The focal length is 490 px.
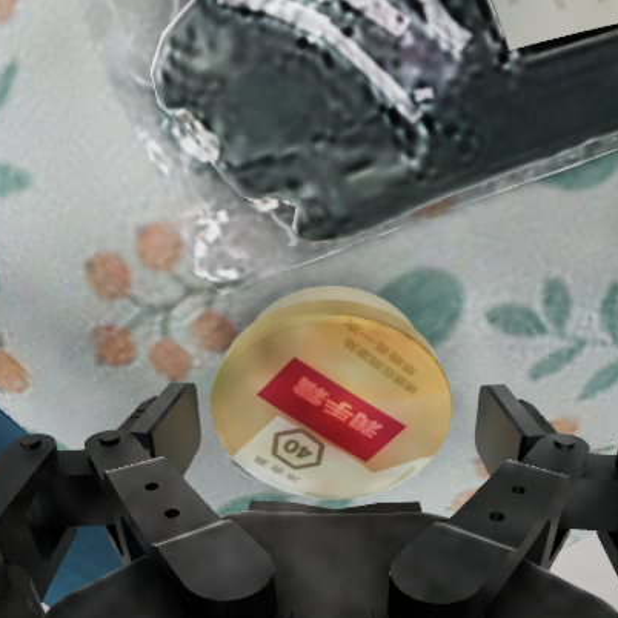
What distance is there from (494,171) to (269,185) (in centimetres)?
6.0

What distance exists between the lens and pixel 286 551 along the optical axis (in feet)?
0.233

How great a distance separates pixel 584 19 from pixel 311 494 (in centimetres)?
16.9

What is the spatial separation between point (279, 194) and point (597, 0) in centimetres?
10.1

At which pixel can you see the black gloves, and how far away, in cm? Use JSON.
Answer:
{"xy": [323, 122], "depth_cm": 11.6}

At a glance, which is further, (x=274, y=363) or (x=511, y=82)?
(x=274, y=363)

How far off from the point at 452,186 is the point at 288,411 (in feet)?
0.265

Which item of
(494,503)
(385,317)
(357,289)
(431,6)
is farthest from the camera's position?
(357,289)

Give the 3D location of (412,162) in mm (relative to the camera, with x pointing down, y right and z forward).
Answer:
(-37, 26, 119)

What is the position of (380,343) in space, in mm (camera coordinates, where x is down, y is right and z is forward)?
(10, 20, 134)

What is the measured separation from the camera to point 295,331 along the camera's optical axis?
0.134 m

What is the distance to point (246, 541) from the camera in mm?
61

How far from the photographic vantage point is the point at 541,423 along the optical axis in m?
0.117

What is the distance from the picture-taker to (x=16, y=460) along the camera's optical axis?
0.296ft

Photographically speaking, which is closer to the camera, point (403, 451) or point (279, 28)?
point (279, 28)

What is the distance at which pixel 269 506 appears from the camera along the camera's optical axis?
0.278 feet

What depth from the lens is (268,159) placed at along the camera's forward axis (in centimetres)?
12.2

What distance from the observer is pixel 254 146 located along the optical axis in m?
0.120
